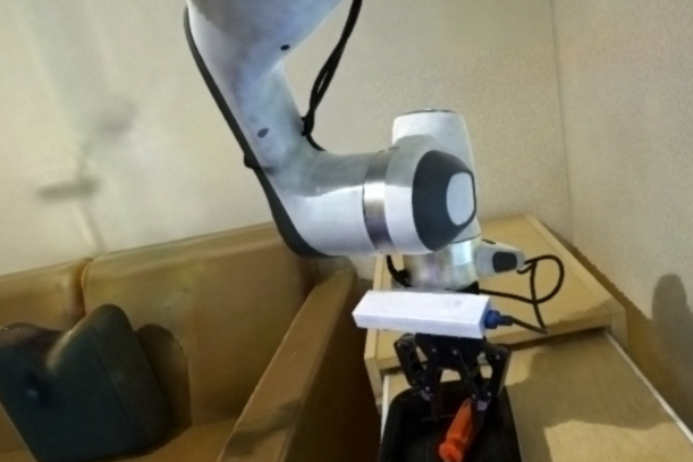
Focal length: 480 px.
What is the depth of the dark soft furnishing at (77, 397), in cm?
106.0
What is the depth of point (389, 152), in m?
0.417
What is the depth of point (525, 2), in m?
1.065
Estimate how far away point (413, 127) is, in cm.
45.1
